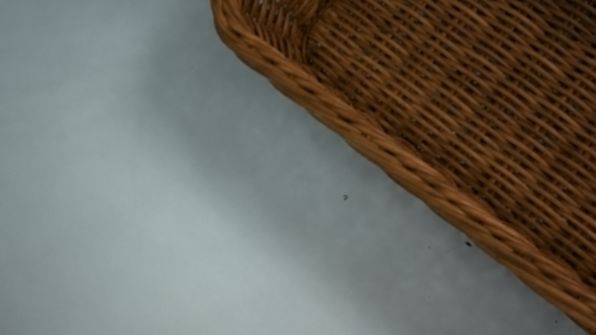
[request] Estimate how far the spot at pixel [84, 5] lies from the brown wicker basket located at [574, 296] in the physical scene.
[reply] About 13.6 inches.
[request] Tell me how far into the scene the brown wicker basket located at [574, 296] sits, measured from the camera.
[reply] About 8.5 inches.
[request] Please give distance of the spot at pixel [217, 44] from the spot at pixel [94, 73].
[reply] About 3.5 inches.
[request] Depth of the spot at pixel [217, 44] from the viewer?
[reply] About 13.3 inches.
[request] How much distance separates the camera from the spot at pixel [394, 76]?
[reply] About 12.1 inches.
